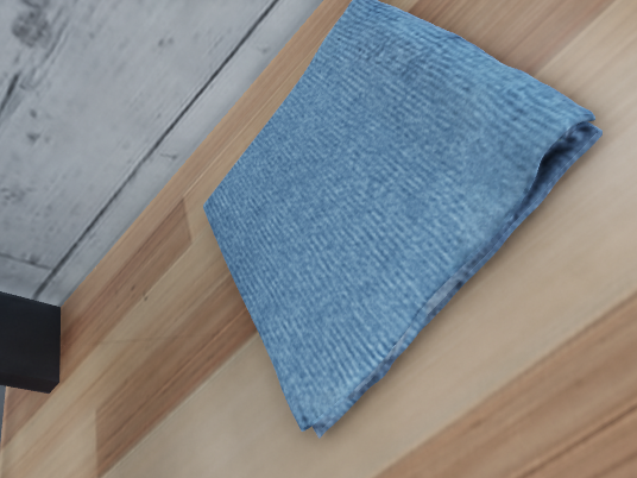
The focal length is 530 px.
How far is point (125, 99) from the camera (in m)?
0.211
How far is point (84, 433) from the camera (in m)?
0.216
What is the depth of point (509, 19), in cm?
14.4
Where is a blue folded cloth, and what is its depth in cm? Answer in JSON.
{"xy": [330, 196], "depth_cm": 15.8}
